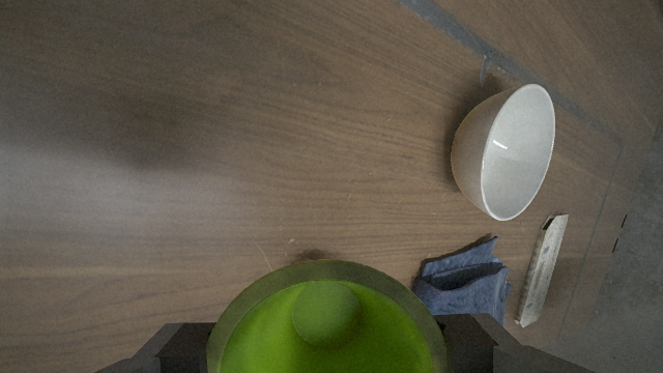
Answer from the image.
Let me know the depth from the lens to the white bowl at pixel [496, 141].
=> 38.7 cm
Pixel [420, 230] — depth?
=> 36.7 cm
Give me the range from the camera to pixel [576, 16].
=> 45.8 cm
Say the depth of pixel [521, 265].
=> 55.1 cm
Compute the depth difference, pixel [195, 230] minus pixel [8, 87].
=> 6.7 cm
